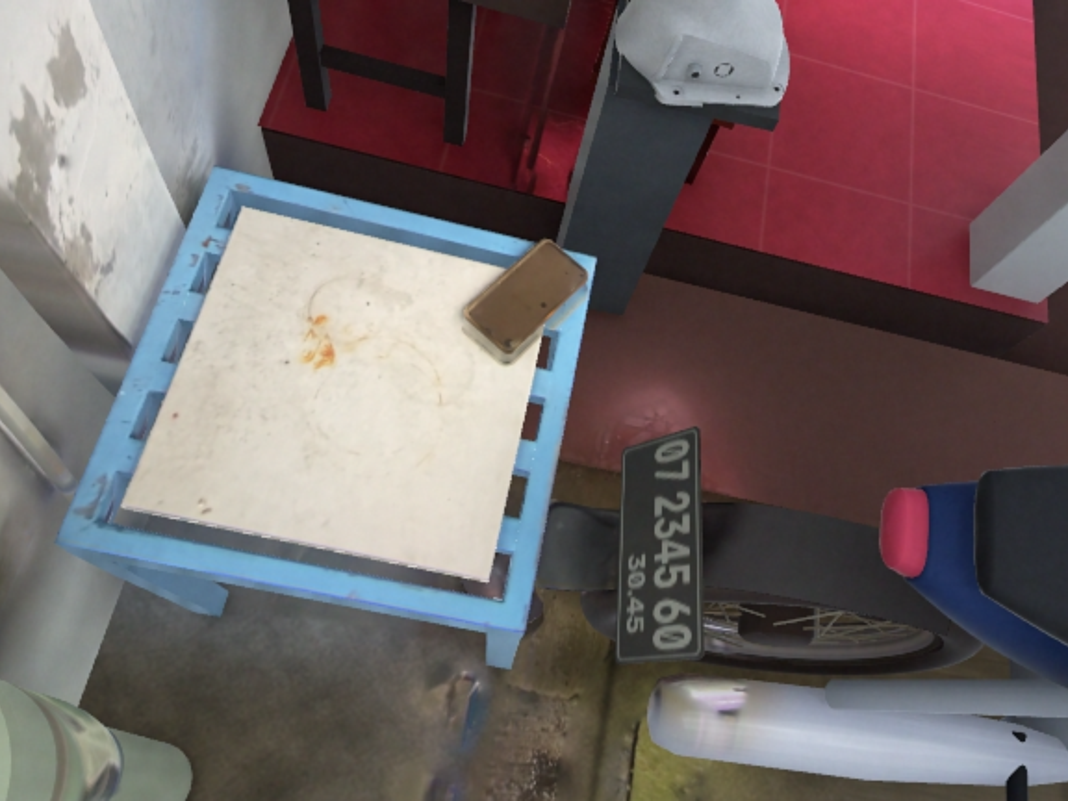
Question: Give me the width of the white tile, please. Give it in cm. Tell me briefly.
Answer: About 38 cm, judging by the image.

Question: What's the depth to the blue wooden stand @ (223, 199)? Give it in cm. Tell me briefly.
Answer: Depth: 107 cm.

